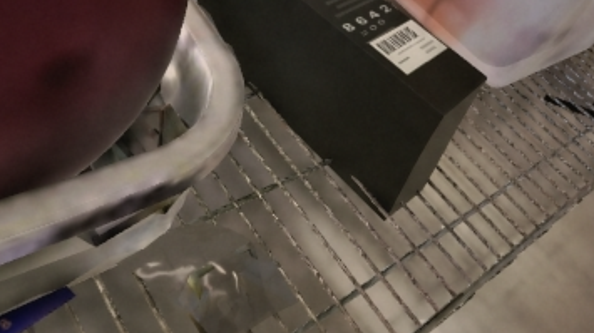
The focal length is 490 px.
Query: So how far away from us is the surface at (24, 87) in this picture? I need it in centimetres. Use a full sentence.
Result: From the lens, the surface at (24, 87) is about 15.6 cm away.
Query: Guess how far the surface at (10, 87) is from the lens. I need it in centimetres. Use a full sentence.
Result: The surface at (10, 87) is at a depth of 15.2 cm.
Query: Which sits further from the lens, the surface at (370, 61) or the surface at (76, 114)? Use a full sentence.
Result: Ranking the surface at (76, 114) and the surface at (370, 61) by depth, the farther comes out as the surface at (370, 61).
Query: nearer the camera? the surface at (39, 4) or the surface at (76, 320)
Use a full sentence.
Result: In the comparison between the surface at (39, 4) and the surface at (76, 320), the closer to the camera is the surface at (39, 4).
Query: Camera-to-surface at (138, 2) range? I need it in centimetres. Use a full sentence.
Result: The camera sees the surface at (138, 2) at a depth of 17.5 cm.
